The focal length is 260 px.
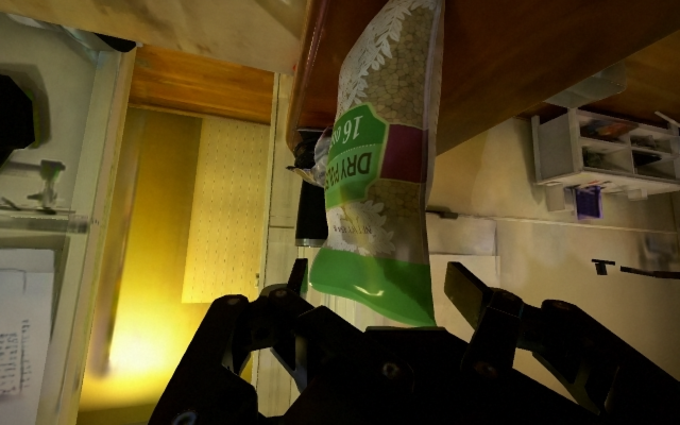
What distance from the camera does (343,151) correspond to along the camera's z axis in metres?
0.160

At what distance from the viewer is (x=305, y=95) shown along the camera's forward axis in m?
0.299

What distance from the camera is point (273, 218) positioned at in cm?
156.2

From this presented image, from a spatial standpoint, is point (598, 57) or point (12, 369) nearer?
point (598, 57)

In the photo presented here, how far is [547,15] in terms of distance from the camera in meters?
0.188

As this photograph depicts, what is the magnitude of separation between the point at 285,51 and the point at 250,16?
2.95 inches

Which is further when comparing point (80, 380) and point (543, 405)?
point (80, 380)

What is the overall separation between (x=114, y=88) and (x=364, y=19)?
5.976 ft

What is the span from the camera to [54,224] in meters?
1.272

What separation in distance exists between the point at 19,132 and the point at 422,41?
1871 millimetres

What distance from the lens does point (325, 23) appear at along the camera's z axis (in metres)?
0.203

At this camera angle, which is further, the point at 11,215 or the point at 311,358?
the point at 11,215

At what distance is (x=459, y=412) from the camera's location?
0.065m

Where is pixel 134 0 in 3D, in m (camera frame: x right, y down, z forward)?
(-0.285, -0.293, 0.356)

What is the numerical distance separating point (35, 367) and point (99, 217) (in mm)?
713

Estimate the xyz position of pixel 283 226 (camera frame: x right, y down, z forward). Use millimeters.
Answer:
(-348, 88, 1572)

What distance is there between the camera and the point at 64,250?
1.257 metres

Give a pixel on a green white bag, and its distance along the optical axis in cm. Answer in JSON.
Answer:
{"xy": [374, 164], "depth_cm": 14.5}
